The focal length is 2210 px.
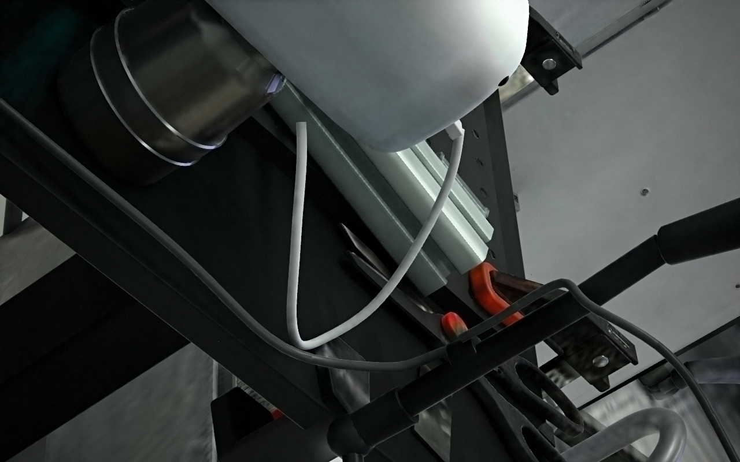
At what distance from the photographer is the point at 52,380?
130.2cm

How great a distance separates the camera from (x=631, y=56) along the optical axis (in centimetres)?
156.8

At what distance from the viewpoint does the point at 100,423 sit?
1.691 m

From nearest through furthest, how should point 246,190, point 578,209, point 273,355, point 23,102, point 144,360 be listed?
point 23,102, point 273,355, point 246,190, point 144,360, point 578,209

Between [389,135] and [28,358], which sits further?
[28,358]

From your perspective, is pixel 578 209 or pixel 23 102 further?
pixel 578 209

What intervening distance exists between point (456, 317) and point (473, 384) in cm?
3.4

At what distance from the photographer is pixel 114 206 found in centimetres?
91.6

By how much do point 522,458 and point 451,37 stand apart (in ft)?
0.944

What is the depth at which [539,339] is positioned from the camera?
923 mm

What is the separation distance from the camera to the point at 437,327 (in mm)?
1091

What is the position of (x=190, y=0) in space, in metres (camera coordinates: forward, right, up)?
(0.894, -0.073, 0.094)

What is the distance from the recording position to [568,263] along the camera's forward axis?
5.574 ft

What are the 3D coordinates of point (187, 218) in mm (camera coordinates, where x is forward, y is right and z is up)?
(961, -79, 6)

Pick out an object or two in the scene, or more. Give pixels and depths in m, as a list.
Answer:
- dark grey cylinder (168, 79): 0.897 m

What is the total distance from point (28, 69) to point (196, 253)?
10.8cm

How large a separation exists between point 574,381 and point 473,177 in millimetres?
588

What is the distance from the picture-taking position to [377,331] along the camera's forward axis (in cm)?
105.4
